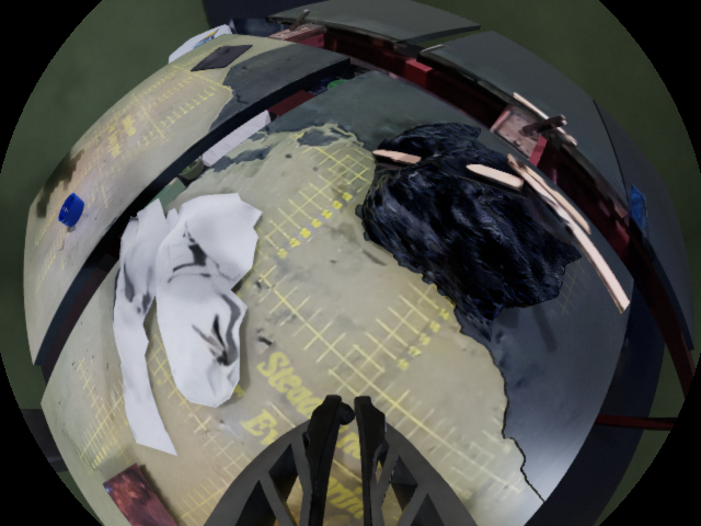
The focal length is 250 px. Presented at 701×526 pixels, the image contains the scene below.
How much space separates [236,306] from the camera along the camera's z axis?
0.14 meters

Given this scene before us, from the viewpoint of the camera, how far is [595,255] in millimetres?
84

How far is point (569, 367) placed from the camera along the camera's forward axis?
0.409ft

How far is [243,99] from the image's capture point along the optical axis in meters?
0.22

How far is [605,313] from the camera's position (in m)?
0.14

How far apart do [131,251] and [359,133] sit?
211mm

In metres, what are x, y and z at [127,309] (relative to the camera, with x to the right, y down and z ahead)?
(-0.162, 0.034, 0.128)

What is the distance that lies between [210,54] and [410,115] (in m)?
0.40

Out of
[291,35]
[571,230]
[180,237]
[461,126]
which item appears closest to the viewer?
[571,230]

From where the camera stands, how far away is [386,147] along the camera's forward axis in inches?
7.12

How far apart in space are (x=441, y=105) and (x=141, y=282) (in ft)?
1.04

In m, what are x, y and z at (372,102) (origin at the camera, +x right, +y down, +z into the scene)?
(0.022, -0.160, 0.212)

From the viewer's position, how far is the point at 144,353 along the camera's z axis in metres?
0.12

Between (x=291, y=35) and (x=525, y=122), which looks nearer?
(x=525, y=122)

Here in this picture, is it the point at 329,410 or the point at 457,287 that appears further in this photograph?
the point at 457,287

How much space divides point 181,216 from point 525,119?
38.8 cm

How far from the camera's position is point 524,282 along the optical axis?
0.11 m
